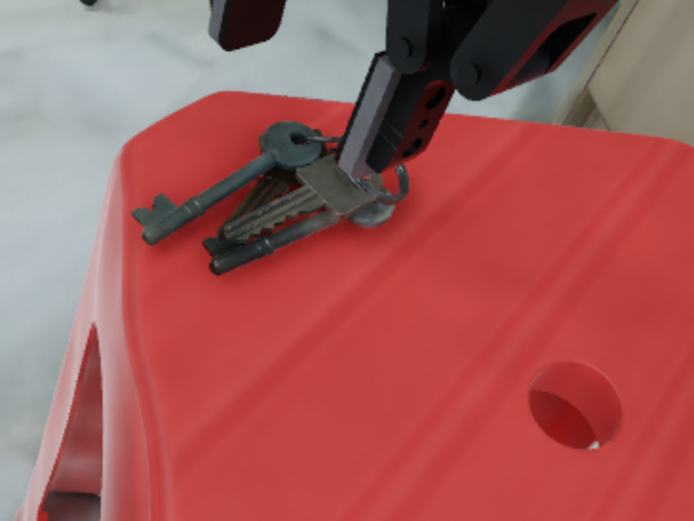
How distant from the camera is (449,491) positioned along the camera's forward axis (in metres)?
0.249

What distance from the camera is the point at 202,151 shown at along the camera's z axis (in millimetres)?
309

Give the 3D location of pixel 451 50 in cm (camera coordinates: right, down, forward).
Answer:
(2.2, -4.6, 19.6)

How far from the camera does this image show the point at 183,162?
0.303m

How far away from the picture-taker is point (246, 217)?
11.09 inches

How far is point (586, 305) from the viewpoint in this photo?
313 mm

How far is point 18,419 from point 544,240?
521 mm

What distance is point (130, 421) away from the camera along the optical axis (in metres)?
0.249

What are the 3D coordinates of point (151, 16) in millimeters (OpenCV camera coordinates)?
(-249, -310, 1101)

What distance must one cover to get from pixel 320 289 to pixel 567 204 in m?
0.116

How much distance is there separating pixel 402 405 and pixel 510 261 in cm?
8.0

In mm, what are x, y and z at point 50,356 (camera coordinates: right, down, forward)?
(-259, 84, 744)

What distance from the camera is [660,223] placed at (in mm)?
355

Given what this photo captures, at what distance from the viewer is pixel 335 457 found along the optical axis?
0.245m

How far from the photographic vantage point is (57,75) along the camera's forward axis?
0.981 metres
